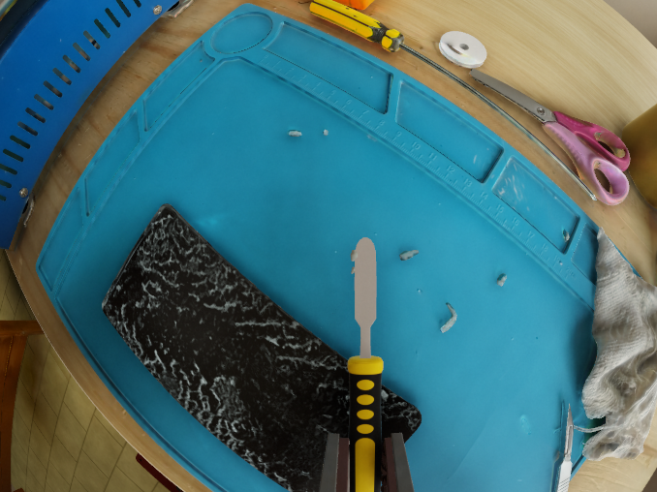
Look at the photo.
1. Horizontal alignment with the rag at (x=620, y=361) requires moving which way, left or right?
Should be right.
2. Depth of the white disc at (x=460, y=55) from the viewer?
14.7 cm or so.
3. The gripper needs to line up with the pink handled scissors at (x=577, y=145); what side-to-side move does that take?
About 12.4 cm to the right, I think.
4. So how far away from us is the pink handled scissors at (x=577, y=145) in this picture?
13.5 cm.
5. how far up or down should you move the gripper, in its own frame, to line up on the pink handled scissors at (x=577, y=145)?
Go 10.9 cm up.
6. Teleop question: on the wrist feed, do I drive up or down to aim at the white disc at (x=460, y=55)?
It's up.
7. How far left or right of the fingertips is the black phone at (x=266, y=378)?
My estimate is 4.1 cm to the left.
